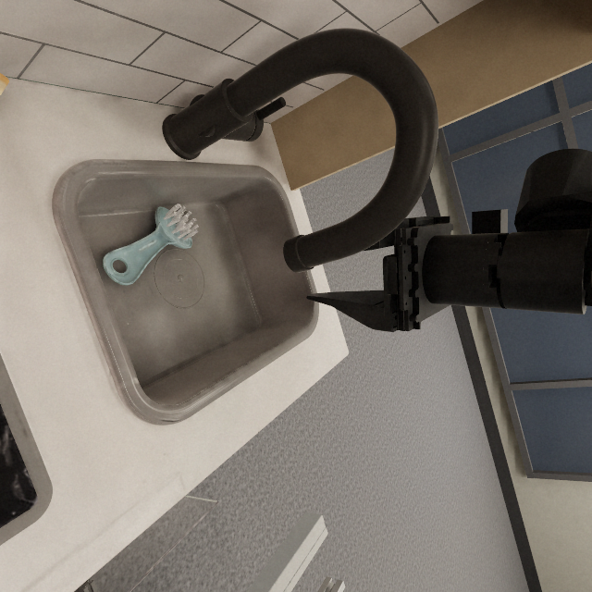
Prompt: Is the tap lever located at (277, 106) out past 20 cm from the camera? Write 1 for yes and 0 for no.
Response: 1

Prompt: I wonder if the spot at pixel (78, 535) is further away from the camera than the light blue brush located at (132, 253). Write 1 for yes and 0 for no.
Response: 0

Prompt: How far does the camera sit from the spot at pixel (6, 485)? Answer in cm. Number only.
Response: 19.0

